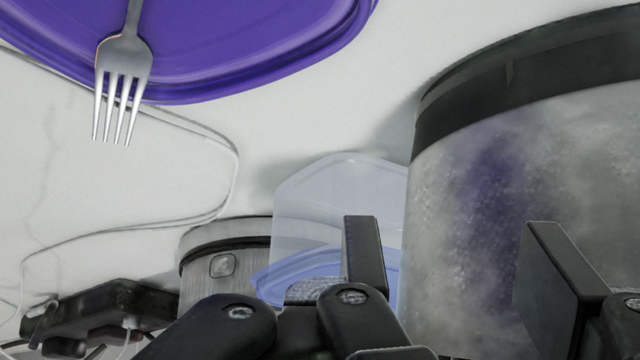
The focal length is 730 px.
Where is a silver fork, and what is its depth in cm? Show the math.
Pixel: (126, 53)
Endpoints: (99, 44), (150, 51)
Apparent size = √((150 - 99)² + (51 - 44)²) = 51 px
True size ≈ 2.4 cm
Distance from the camera = focal length · true size / apparent size = 730 · 2.4 / 51 = 34.4 cm
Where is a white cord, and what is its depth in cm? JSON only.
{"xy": [178, 127], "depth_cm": 41.0}
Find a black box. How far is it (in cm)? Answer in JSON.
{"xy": [83, 317], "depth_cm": 73.5}
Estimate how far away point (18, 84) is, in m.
0.39
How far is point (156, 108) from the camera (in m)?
0.41
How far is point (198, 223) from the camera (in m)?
0.55
